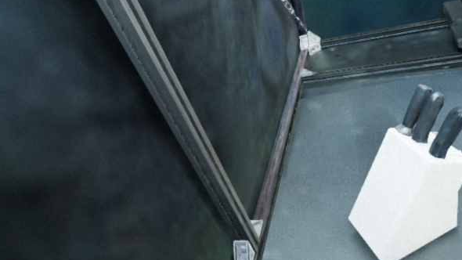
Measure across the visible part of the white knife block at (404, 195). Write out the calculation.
Actual span ≈ 11.3 cm
Edges: (366, 178), (457, 219)
Apparent span = √((457 − 366)² + (219 − 178)²) = 100 px
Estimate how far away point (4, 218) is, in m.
0.192
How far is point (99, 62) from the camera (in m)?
0.267
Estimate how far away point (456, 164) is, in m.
0.359
